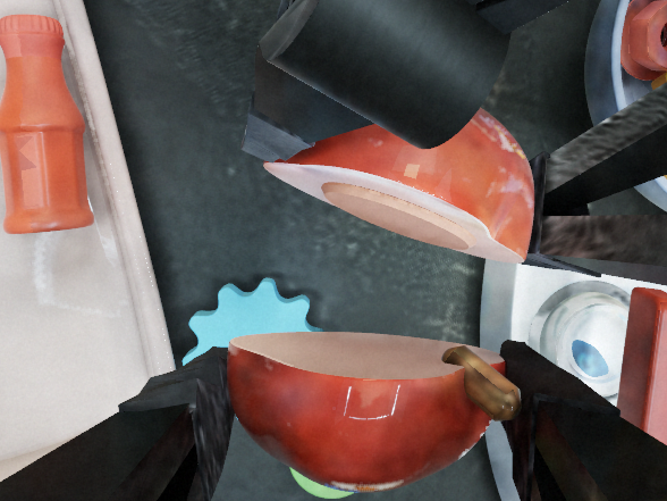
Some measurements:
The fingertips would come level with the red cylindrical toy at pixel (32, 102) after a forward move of 8.2 cm.
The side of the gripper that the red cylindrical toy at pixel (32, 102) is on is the left.
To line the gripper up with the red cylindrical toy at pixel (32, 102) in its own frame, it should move 11.3 cm to the left and 4.7 cm up.
